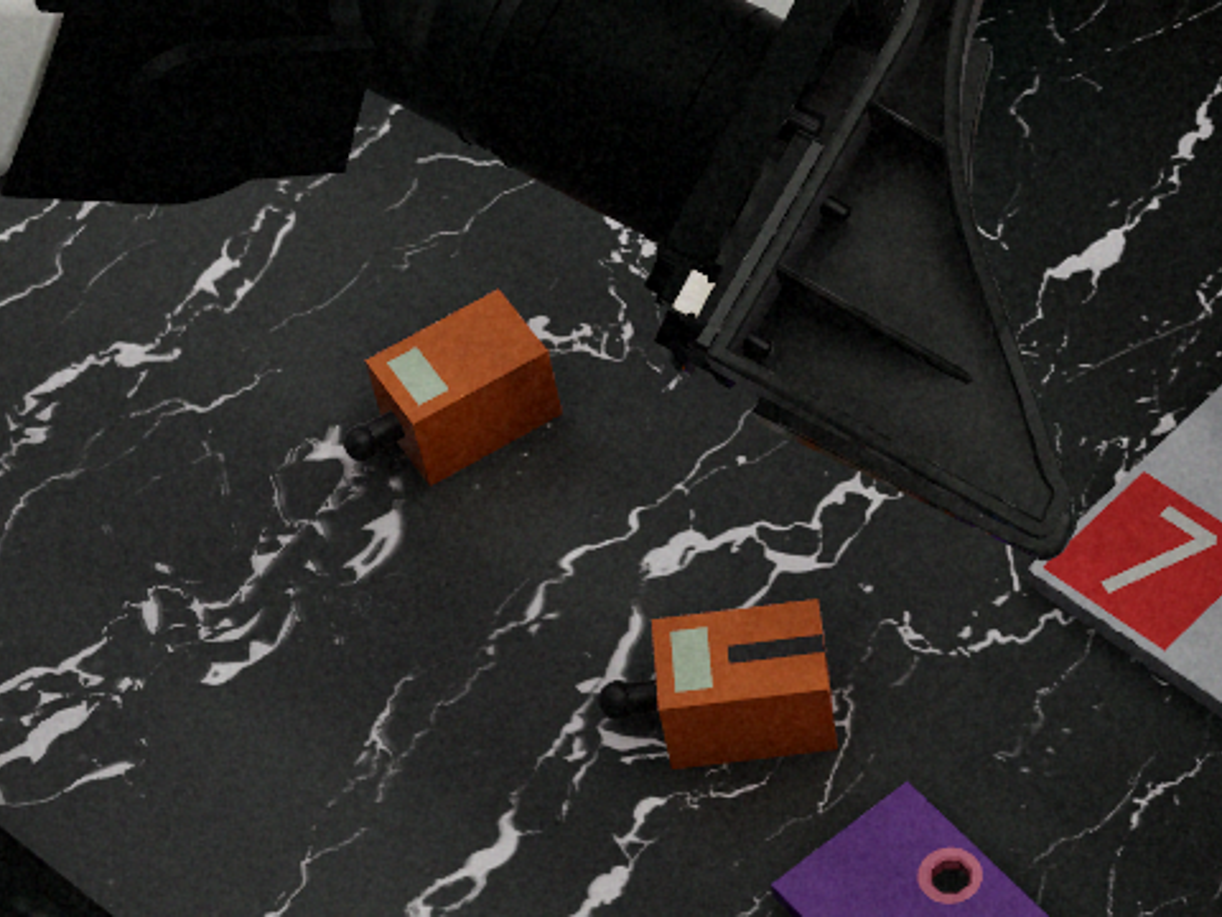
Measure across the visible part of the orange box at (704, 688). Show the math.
True size ≈ 6.5 cm
Opposite edges: (598, 702), (827, 674)
Size in the image = √((827 − 598)² + (702 − 674)²) = 231 px
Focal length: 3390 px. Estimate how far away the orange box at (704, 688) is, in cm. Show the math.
Depth = focal length × true size ÷ size in the image = 3390 × 6.5 ÷ 231 = 95.4 cm
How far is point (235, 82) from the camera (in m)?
0.711
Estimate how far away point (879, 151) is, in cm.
72.0
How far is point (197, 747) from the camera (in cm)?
95.8
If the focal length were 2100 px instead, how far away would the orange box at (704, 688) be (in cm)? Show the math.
Depth = focal length × true size ÷ size in the image = 2100 × 6.5 ÷ 231 = 59.1 cm
